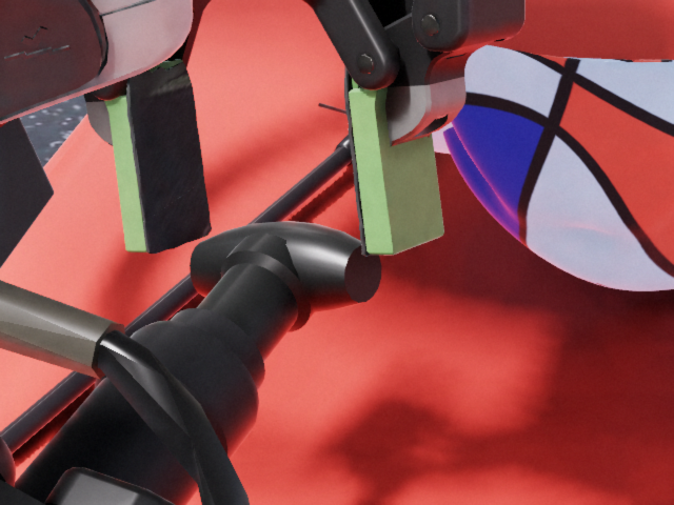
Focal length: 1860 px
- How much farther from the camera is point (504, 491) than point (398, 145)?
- 12.3 cm
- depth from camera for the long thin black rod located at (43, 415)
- 55.9 cm
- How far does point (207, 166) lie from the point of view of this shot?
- 72.0 cm
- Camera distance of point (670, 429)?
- 57.5 cm
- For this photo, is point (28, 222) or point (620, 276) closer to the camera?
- Point (28, 222)
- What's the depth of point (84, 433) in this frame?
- 39.4 cm
